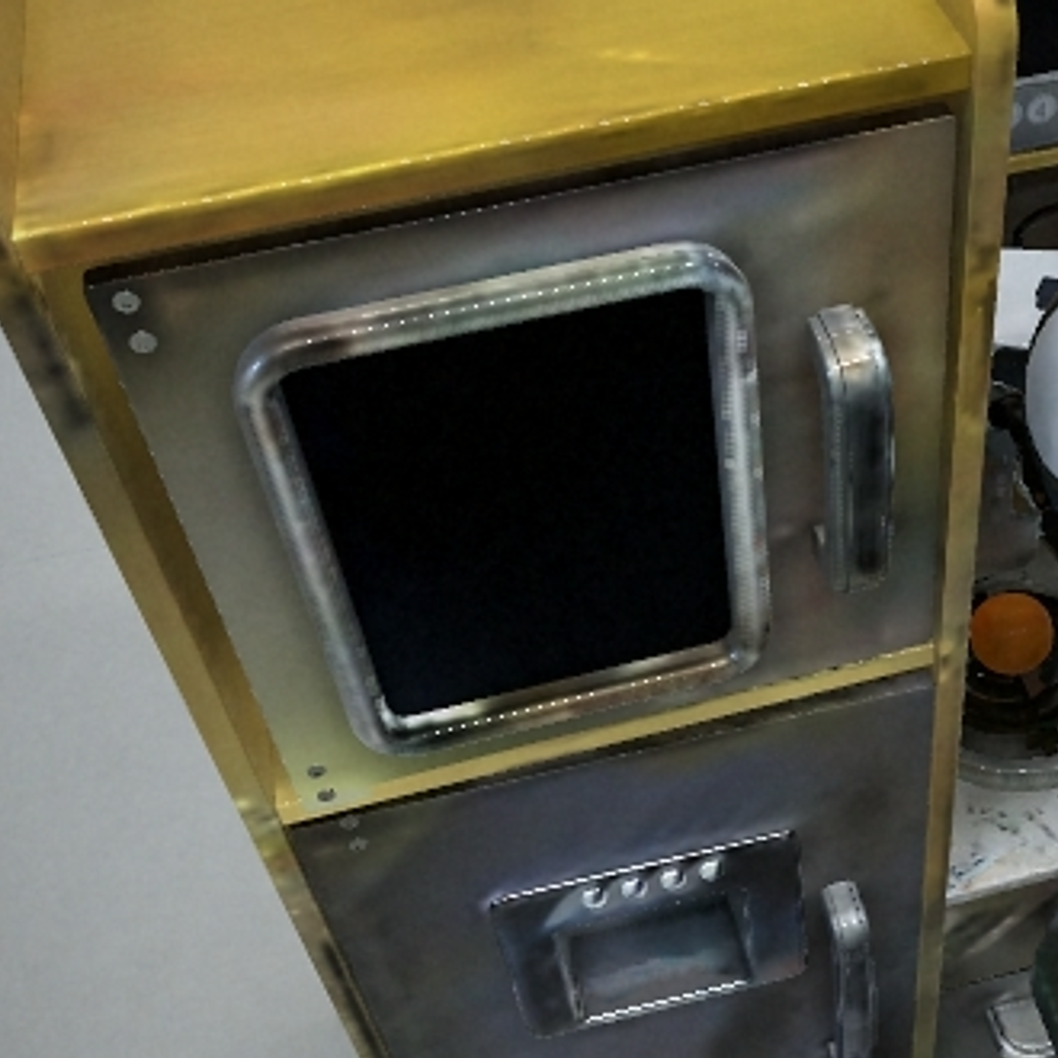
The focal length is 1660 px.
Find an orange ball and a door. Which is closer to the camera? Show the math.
Orange ball: at (1024, 646), depth: about 83.3 cm
Door: at (415, 434), depth: about 50.5 cm
Compare the depths: 50.5 < 83.3
Closer to the camera: door
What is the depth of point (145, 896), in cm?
148.1
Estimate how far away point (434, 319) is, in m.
0.46
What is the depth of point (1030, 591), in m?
0.89
